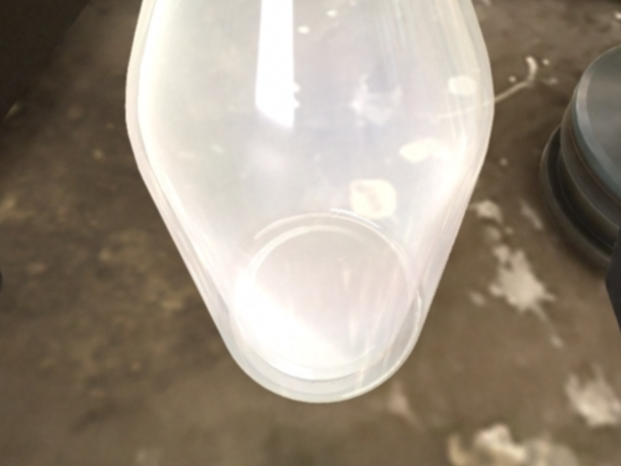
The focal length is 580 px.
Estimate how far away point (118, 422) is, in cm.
18.4
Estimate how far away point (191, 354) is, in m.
0.196
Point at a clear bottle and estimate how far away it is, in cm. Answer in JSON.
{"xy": [288, 16], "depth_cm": 7.0}
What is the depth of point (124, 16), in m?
0.288
